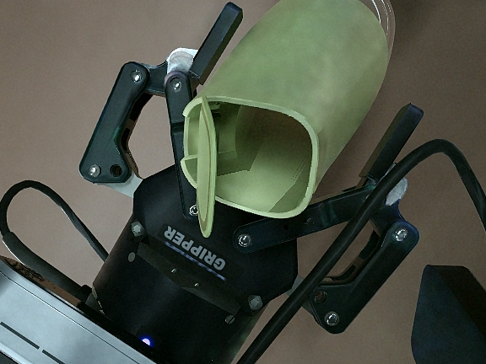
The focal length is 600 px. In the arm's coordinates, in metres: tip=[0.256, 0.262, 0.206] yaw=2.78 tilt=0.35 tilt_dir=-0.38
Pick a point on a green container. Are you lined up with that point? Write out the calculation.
Green container: at (338, 46)
Spot straight below the gripper: (346, 34)
Error right in the image ≈ 0.011 m
Error up in the image ≈ 0.022 m
Image right, in the arm's axes = (cos(yaw), sin(yaw)) = (cos(2.78), sin(2.78)) = (-0.935, 0.354)
Image up, in the arm's axes = (-sin(yaw), cos(yaw)) = (-0.354, -0.935)
Move = error right × image right + error up × image up = 0.011 × (-0.935, 0.354) + 0.022 × (-0.354, -0.935) = (-0.018, -0.017) m
Target = tip + move = (0.256, 0.262) + (-0.018, -0.017) = (0.238, 0.245) m
Distance to move = √((-0.018)² + (-0.017)²) = 0.025 m
Lined up (within 0.02 m)? 0.025 ≥ 0.02, so no
